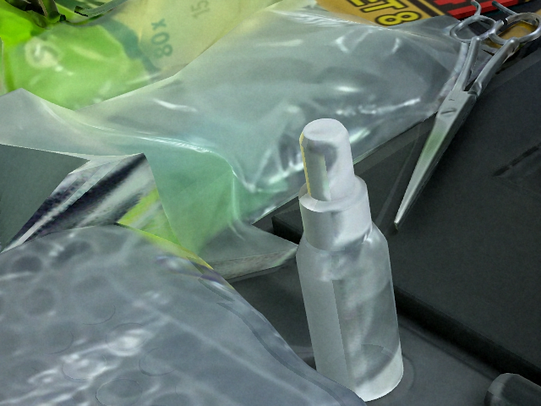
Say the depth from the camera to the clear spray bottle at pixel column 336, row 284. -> It's roughly 0.519 meters from the lens.
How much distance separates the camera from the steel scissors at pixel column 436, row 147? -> Depth: 0.639 meters.
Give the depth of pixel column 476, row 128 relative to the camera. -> Approximately 0.654 meters.
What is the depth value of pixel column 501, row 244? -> Somewhere near 0.588 meters.
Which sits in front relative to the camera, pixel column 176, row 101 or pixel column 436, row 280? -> Pixel column 436, row 280 is nearer.
